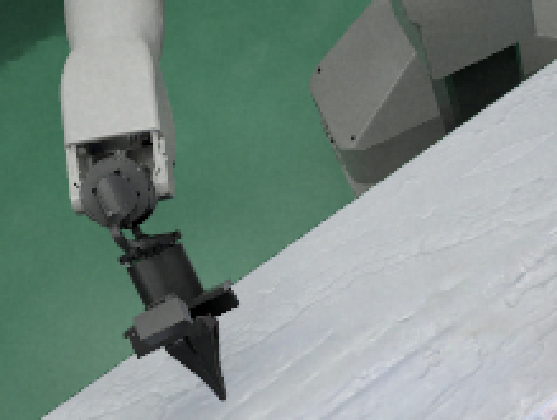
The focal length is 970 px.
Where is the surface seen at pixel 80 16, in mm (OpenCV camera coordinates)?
(-200, -197, 1025)

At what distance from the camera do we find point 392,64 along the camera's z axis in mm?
1654

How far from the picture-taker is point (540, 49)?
1.655 m

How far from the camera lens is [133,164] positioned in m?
0.917

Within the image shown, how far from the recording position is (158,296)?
0.921 meters

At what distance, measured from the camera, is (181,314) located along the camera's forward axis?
84.5cm

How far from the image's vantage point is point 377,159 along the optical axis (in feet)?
5.663

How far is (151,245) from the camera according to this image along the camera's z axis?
910 millimetres

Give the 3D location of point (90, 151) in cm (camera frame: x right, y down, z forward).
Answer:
(-18.1, -5.7, 97.7)

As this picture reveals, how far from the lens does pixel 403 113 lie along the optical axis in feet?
5.490

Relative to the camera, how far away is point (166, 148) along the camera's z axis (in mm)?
956

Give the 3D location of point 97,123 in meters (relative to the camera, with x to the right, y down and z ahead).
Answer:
(-0.169, -0.082, 0.948)
